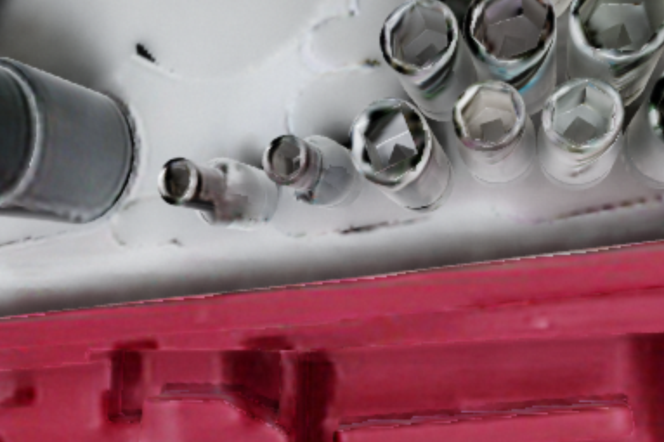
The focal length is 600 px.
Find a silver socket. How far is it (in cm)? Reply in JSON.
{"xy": [618, 40], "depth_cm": 8.7}
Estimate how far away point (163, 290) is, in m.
0.12
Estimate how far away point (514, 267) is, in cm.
7.7
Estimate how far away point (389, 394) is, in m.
0.09
